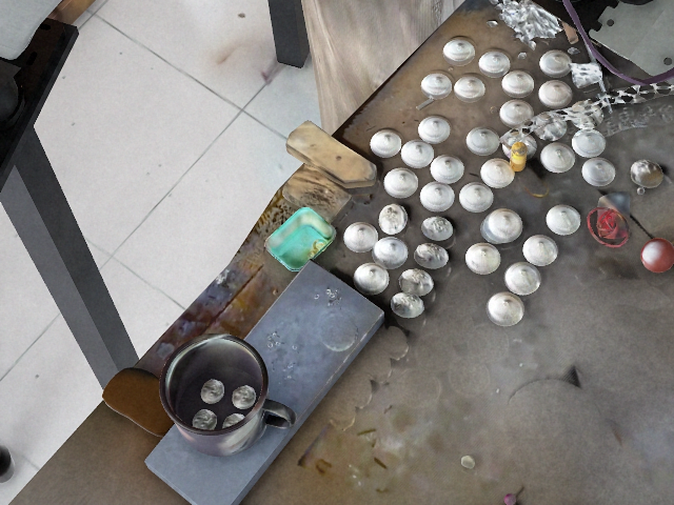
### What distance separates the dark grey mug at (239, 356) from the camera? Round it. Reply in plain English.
Around 113 centimetres.

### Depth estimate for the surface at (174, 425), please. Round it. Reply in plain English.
Approximately 114 centimetres.

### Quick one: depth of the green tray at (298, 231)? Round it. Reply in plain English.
123 centimetres.

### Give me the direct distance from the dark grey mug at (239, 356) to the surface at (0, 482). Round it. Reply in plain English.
96 centimetres or so.

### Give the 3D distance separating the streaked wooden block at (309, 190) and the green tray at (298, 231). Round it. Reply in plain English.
Roughly 4 centimetres.

